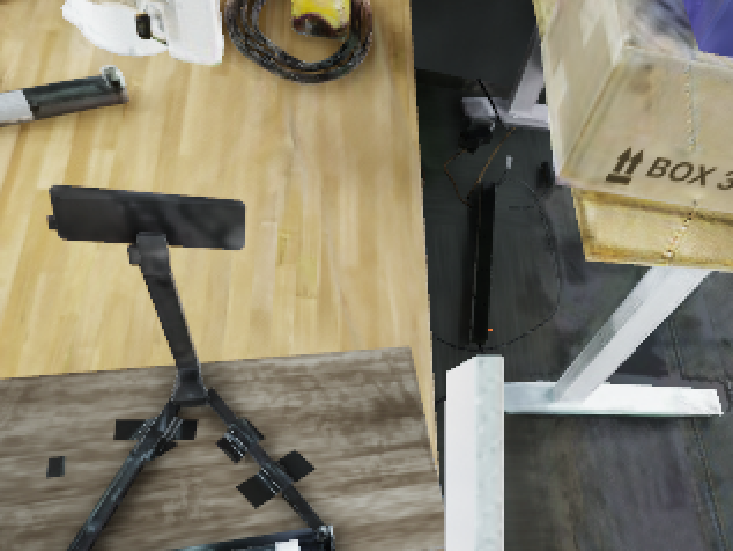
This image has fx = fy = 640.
How far do you reckon the small stand at pixel (x=42, y=487) is from point (x=613, y=445)?
A. 273.8 cm
B. 143.2 cm
C. 1000.7 cm
D. 523.4 cm
B
Say whether the black stand at pixel (x=93, y=207) is located less than 90 cm from the camera that shot this.
A. Yes
B. No
A
How far away from the viewer does point (x=576, y=545) sit?
A. 77.0 cm
B. 141.9 cm
B
When you look at this picture and think about how far things are from the camera, which would you say is nearer, the small stand at pixel (x=42, y=487) or point (x=613, y=445)?
A. point (x=613, y=445)
B. the small stand at pixel (x=42, y=487)
B
